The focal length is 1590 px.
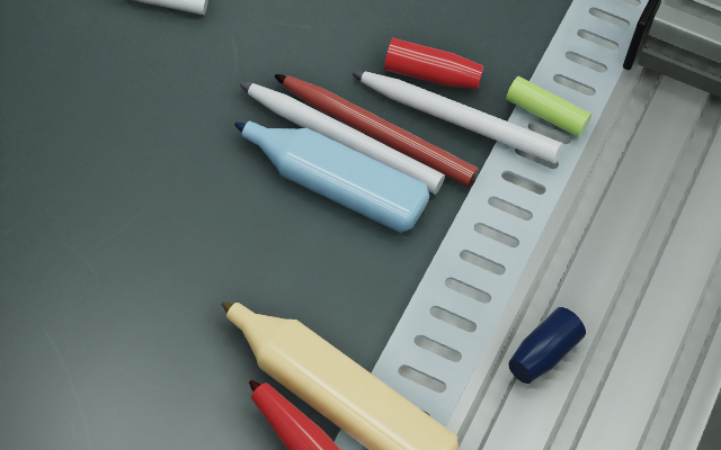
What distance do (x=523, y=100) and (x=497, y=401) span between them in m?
0.13

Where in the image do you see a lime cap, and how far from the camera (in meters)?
(523, 97), 0.649 meters

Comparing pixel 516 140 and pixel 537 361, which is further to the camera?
pixel 516 140

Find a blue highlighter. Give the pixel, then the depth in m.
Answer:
[349,183], 0.617 m

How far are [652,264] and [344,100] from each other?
0.459 ft

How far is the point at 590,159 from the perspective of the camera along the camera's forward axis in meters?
0.65

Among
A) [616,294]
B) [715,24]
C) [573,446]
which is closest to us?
[573,446]

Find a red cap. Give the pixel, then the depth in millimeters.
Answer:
(439, 73), 657 millimeters

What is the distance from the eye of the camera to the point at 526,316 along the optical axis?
0.61 metres

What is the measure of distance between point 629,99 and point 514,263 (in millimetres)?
108

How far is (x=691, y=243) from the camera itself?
0.63 metres

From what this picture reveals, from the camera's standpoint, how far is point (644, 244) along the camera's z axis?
0.64 m

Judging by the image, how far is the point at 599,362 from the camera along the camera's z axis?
0.60m

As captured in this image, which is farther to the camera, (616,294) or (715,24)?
(715,24)

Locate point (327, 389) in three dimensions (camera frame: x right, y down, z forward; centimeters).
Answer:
(-1.2, 5.8, 56.0)

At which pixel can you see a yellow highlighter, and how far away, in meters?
(323,386), 0.561 meters

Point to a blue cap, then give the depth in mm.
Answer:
(561, 323), 583 mm

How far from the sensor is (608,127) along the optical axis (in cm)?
65.7

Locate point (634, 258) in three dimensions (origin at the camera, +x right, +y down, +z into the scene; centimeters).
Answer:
(10.9, 1.3, 63.1)

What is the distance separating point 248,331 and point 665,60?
21.9cm

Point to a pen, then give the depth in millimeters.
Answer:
(448, 108), 646 millimeters

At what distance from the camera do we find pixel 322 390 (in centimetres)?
56.0

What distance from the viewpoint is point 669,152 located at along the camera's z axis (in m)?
0.65
